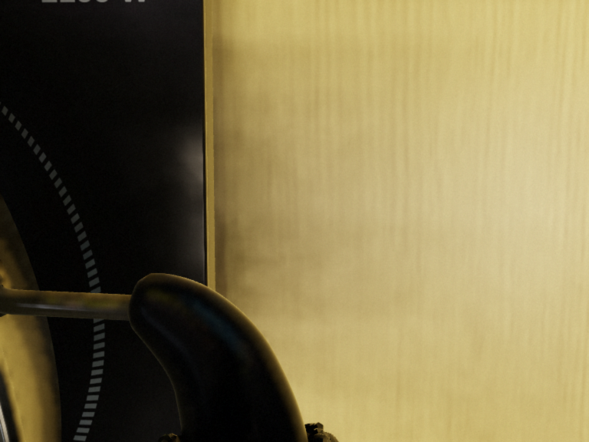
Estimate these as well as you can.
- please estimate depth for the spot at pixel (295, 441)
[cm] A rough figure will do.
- 8 centimetres
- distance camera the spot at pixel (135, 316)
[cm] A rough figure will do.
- 8 centimetres
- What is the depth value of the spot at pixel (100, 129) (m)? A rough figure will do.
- 0.18 metres
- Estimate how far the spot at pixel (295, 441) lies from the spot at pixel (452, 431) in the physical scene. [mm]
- 187 millimetres
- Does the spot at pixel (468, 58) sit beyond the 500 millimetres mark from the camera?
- no
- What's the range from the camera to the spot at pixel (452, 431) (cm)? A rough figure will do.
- 24 centimetres
